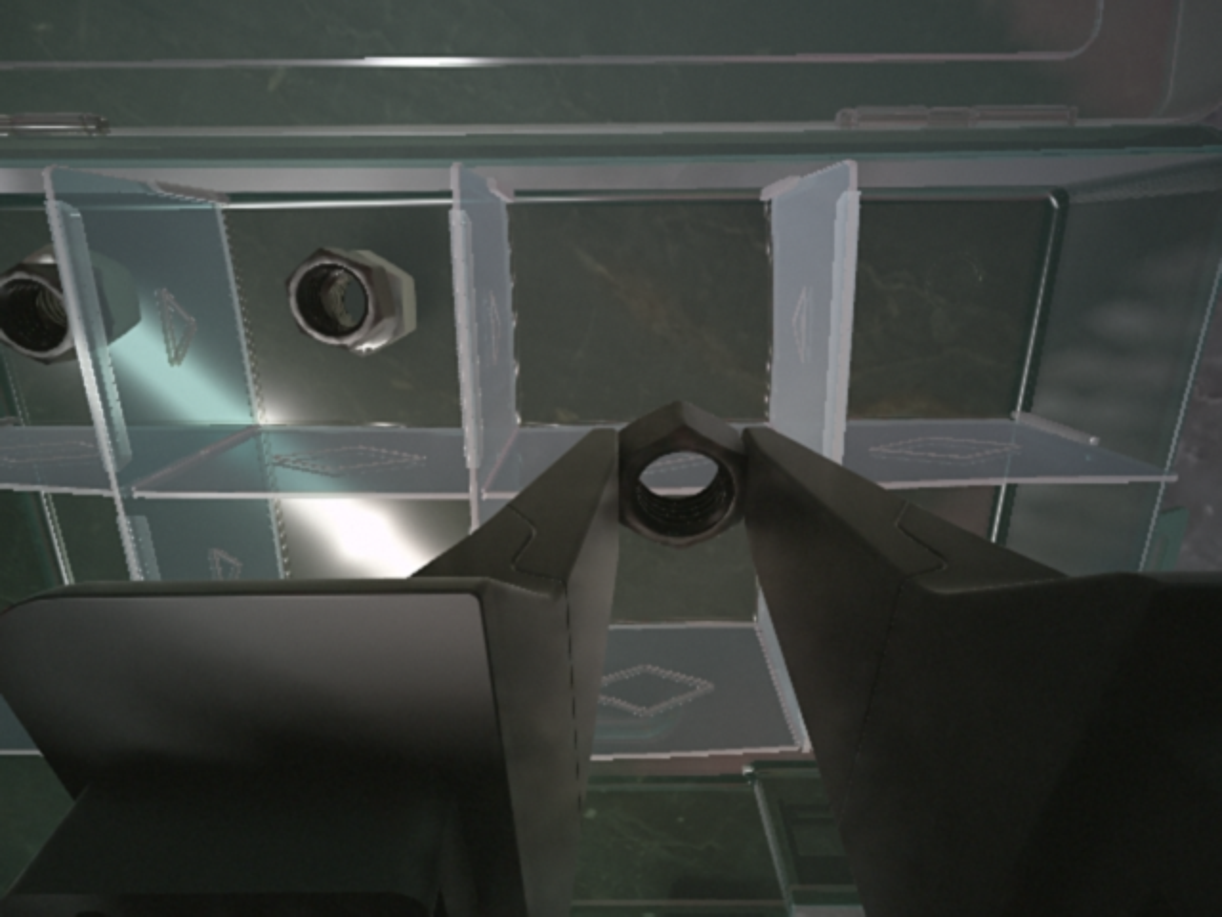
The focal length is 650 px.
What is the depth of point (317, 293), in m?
0.158
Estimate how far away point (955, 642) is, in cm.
5.1
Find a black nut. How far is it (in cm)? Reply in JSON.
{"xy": [686, 522], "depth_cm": 10.9}
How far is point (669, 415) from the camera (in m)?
0.103
